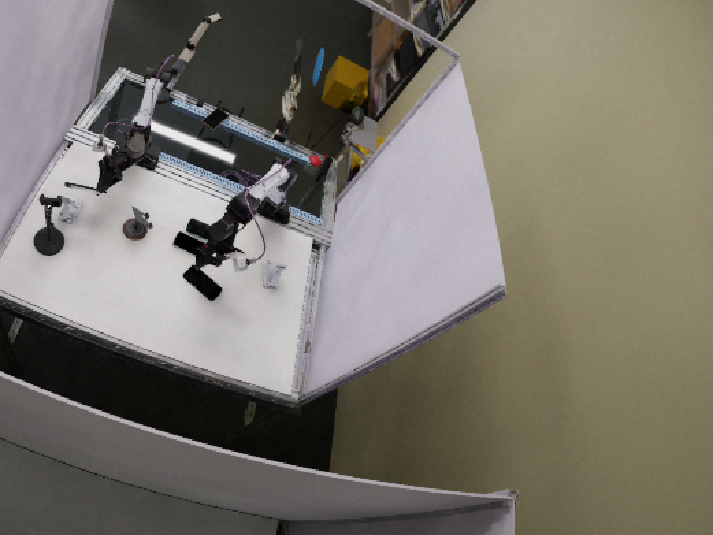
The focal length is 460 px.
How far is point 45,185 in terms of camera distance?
4.664 feet

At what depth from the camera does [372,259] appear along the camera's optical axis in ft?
5.209

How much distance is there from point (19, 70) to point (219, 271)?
1.004m

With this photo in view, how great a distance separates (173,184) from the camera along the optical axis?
1742 mm

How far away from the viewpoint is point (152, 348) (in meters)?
1.390

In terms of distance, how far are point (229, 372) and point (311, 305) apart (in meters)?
0.474

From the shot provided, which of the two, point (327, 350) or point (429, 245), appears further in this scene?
point (327, 350)

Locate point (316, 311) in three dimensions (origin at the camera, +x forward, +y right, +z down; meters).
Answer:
(1.864, -0.161, 0.178)

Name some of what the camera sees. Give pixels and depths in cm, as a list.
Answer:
- black phone stand [51,241]: 132.8 cm

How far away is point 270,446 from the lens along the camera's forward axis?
2.364 meters

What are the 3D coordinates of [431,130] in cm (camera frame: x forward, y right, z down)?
(154.2, 26.6, -47.2)

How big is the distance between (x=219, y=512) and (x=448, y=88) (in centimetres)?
161.1

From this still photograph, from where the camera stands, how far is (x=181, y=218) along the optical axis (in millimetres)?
1688

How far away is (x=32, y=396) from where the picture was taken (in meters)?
0.436

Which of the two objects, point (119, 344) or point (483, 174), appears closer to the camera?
point (483, 174)

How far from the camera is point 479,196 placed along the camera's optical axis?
116.4 cm

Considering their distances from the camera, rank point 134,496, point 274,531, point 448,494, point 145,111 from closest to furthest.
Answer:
point 448,494 → point 134,496 → point 274,531 → point 145,111

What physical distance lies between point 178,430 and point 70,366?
2.132ft
